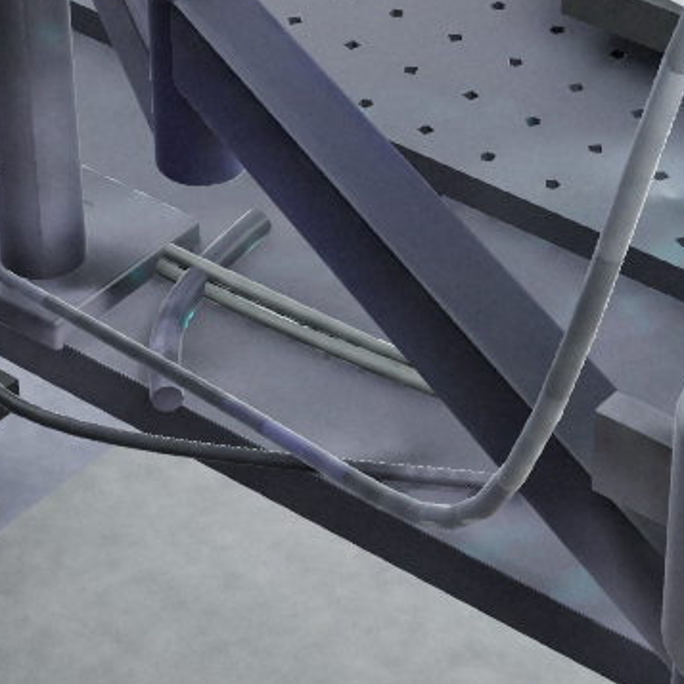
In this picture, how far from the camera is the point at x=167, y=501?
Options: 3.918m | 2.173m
2.173m
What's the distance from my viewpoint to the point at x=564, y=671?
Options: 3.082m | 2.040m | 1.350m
2.040m
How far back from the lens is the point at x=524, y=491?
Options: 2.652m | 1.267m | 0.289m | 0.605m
0.605m
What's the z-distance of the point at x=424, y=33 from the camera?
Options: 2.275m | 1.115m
1.115m
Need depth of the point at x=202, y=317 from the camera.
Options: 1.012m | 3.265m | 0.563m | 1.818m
1.012m
